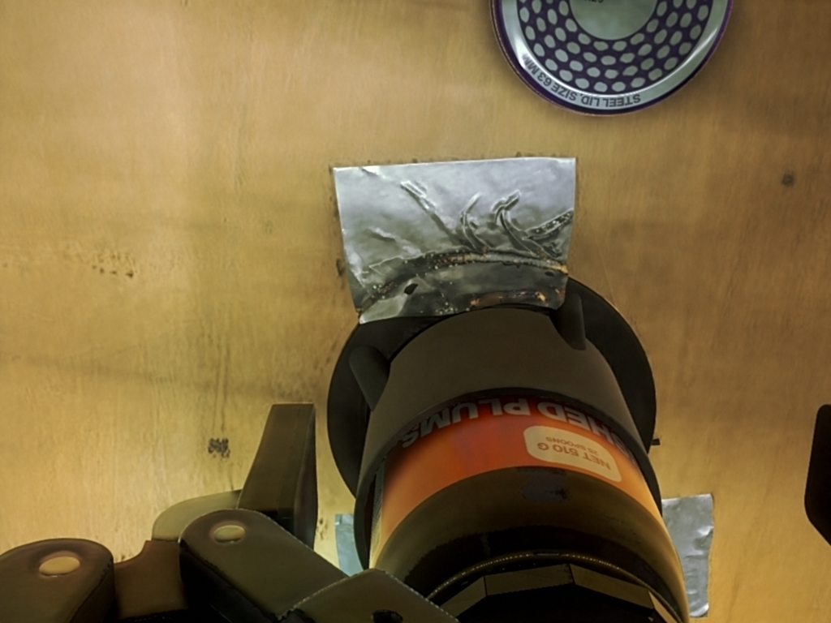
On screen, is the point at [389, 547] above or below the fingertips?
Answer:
below
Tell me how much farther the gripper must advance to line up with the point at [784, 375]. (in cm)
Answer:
11.8 centimetres
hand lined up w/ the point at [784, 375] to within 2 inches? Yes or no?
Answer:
no
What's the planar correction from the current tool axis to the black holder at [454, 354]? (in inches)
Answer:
left 0.5 inches and down 0.6 inches
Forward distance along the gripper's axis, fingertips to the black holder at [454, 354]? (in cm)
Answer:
8.0 centimetres
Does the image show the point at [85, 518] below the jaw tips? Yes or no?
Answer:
yes
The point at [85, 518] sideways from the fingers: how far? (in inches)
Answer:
left 5.2 inches
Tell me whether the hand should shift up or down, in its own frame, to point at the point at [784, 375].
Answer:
down
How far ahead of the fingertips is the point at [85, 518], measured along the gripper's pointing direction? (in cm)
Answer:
12.4 centimetres
